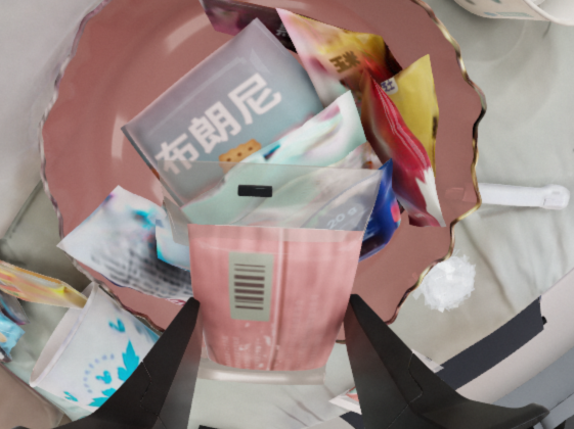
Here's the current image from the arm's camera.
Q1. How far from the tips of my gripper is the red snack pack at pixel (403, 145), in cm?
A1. 9.3 cm

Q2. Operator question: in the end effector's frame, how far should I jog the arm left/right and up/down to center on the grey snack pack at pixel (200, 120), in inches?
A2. left 1.3 in and up 1.8 in

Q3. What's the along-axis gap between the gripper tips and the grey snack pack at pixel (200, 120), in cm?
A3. 7.5 cm

